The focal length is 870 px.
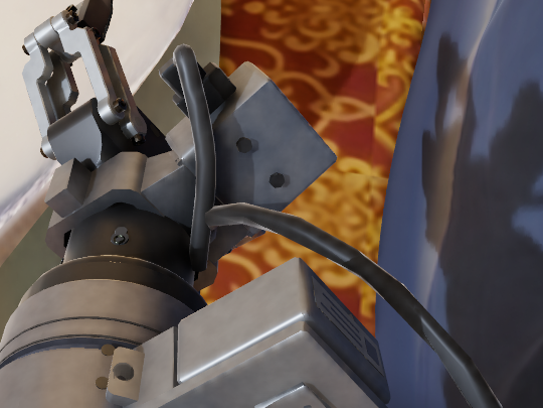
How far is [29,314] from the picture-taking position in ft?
0.873

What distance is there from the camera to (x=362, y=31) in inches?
28.98

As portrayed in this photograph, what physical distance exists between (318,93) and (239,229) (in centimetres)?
39.9

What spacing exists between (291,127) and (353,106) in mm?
398

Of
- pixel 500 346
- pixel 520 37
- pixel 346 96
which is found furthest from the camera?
pixel 346 96

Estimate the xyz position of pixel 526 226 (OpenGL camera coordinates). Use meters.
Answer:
(0.135, -0.011, -0.482)

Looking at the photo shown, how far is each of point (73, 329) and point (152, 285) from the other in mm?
31

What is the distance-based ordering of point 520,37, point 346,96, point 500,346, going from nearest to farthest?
point 500,346 → point 520,37 → point 346,96

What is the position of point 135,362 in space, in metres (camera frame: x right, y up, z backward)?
(-0.038, -0.044, -0.244)

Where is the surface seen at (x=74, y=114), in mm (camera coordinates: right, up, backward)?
(-76, 35, -331)

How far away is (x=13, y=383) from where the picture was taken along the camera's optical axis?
9.67 inches

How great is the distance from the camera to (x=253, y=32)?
0.735 metres

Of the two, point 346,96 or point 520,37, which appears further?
point 346,96

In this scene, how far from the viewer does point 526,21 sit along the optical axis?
53.8cm

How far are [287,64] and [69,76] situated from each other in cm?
38.3

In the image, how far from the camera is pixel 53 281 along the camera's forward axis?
27.6 centimetres

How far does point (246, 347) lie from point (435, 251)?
35.7cm

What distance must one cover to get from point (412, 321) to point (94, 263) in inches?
3.94

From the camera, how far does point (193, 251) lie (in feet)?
1.037

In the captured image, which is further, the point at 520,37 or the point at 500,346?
the point at 520,37

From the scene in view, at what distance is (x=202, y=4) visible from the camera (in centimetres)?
70.6

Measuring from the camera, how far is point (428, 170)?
0.605 metres
